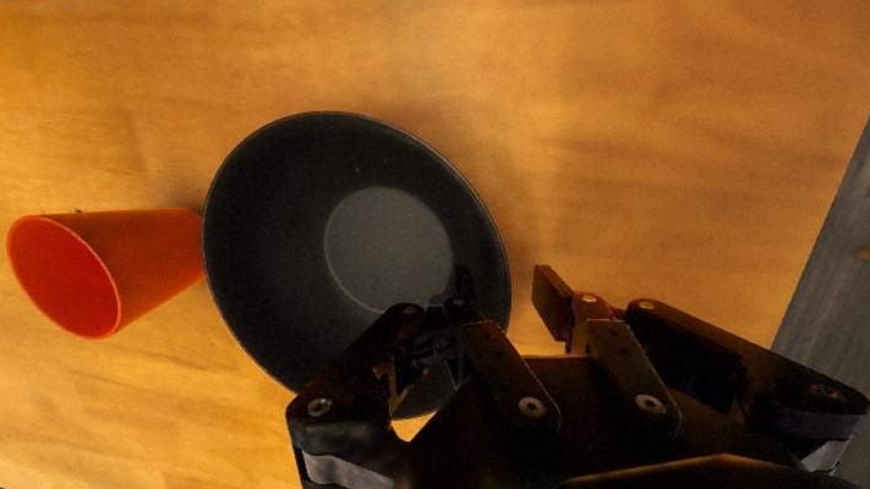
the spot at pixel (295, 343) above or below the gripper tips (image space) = Below.
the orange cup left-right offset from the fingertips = 21 cm to the left.
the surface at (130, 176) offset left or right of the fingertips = 27 cm to the left.
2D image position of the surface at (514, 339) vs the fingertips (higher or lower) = Lower.
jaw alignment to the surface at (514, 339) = 2 cm to the right, 7 cm down.
